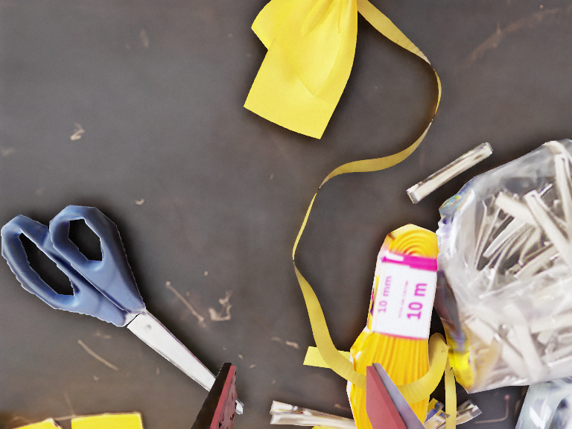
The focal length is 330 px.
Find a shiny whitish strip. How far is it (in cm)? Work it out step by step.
Position in the image: (427, 184)
Endpoints: (410, 197), (490, 145)
Size in the image = sqrt((490 - 410)^2 + (197 - 145)^2) = 95 px
Actual size ≈ 4.7 cm
Distance = focal length * actual size / size in the image = 330 * 4.7 / 95 = 16.3 cm
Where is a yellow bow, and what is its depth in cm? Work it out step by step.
Position in the image: (310, 51)
Endpoints: (263, 62), (350, 70)
Size in the image = sqrt((350 - 263)^2 + (70 - 62)^2) = 87 px
Actual size ≈ 3.9 cm
Distance = focal length * actual size / size in the image = 330 * 3.9 / 87 = 14.8 cm
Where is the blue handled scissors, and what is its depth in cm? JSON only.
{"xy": [115, 296], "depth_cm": 16.4}
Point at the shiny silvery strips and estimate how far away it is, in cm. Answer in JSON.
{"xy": [306, 416], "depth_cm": 18.4}
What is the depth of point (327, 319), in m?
0.179
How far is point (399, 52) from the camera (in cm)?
15.4
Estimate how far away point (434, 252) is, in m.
0.164
